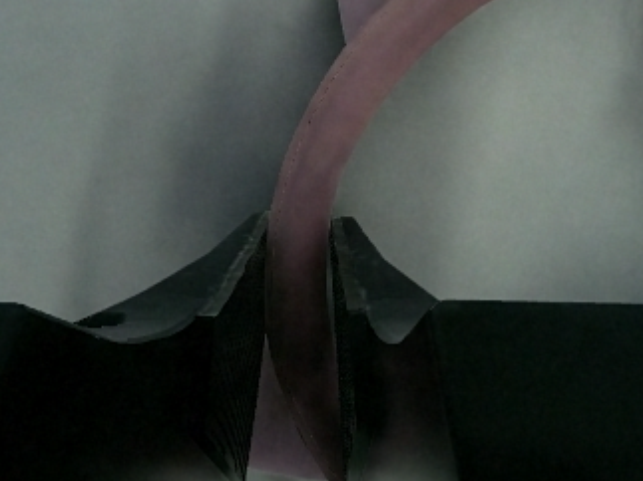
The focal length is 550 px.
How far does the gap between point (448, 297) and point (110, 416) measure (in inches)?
5.30

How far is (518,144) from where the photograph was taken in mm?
160

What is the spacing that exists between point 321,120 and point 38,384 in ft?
0.30

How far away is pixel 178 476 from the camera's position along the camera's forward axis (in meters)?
0.08

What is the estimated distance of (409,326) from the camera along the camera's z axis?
0.07m

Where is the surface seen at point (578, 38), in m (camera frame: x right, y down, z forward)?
(0.074, -0.058, 0.152)

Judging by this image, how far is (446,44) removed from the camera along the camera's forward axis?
0.501 feet

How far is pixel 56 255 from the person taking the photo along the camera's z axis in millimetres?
169

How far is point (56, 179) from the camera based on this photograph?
0.16m

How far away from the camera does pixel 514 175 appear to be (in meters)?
0.16

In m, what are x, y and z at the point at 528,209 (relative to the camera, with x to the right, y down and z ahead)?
(0.063, -0.010, 0.165)

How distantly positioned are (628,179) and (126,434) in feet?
0.52

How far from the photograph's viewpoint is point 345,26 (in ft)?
0.44

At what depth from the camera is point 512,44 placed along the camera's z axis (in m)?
0.15

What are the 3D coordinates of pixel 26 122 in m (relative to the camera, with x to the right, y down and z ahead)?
(-0.086, -0.035, 0.159)

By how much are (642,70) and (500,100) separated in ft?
0.14
